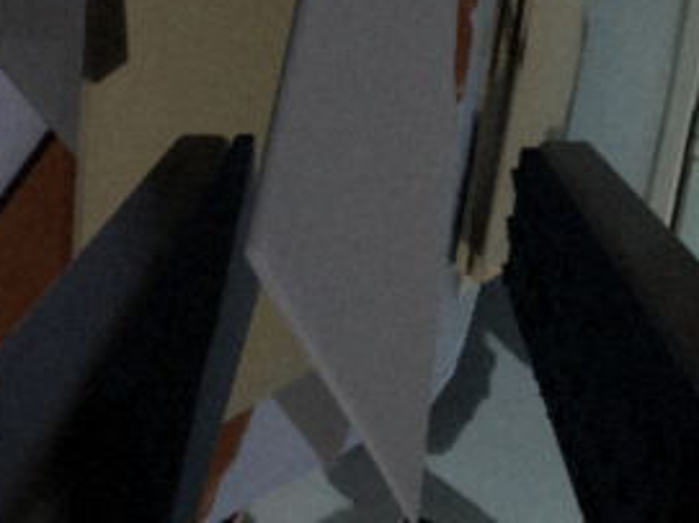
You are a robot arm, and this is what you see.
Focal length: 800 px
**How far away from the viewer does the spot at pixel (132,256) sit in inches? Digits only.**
2.4

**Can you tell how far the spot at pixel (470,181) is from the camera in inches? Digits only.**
16.3

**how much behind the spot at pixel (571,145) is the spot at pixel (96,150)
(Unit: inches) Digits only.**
2.0

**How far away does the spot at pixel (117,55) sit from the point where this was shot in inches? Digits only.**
5.5

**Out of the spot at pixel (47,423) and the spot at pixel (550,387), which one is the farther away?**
spot at pixel (550,387)

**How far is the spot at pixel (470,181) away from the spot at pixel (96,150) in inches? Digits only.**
11.6

